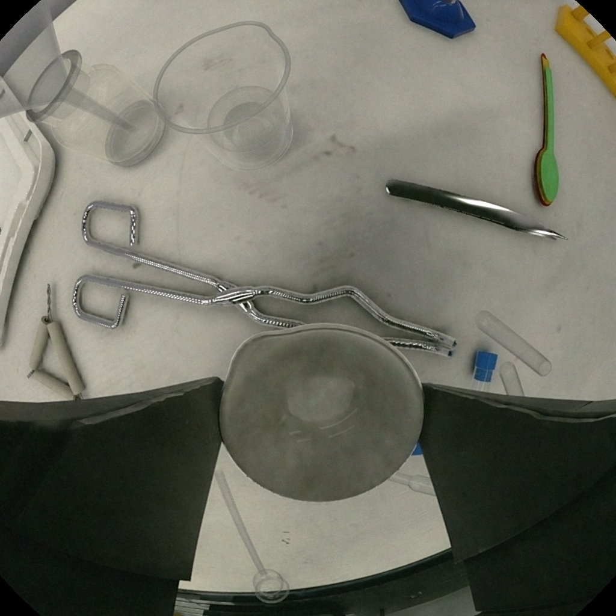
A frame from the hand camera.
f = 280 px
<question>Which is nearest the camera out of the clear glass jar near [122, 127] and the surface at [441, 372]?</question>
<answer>The clear glass jar near [122, 127]</answer>
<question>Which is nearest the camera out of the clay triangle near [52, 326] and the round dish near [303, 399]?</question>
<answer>The round dish</answer>
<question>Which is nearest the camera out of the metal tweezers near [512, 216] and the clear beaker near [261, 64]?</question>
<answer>The clear beaker</answer>
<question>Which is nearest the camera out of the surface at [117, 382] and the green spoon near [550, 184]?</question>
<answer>The green spoon near [550, 184]</answer>
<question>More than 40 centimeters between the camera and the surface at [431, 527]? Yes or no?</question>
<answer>No</answer>
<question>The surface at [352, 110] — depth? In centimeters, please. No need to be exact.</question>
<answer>12 centimeters</answer>
